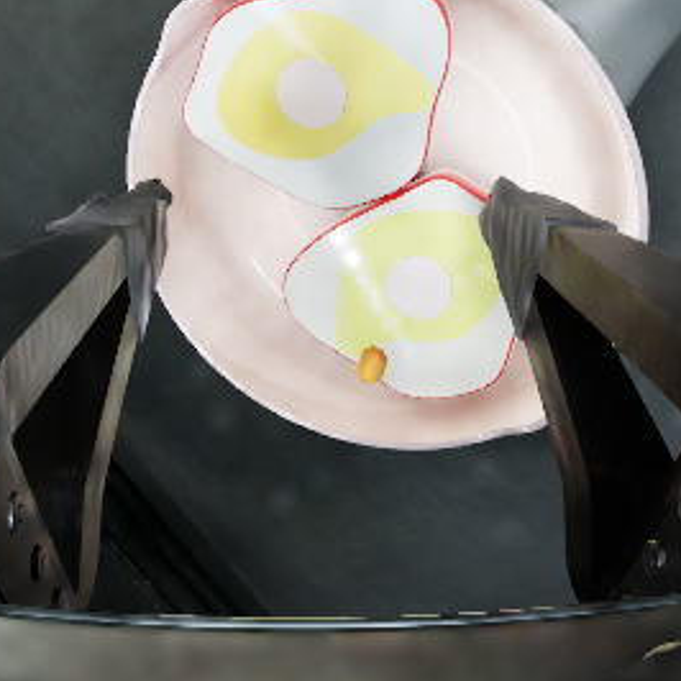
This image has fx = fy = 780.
Estimate the camera's range to the spot at 577,641. Answer: About 66 mm
Estimate the camera's range to the spot at 218,567. Answer: About 317 mm
Estimate the camera's range to the spot at 421,423. Answer: About 192 mm
Estimate the camera's range to the spot at 331,175. Answer: About 171 mm
Estimate the camera's range to the spot at 119,648. Answer: About 63 mm
Estimate the camera's range to the spot at 551,131. Answer: About 168 mm
Let me know the depth of the spot at 375,90. Answer: About 157 mm
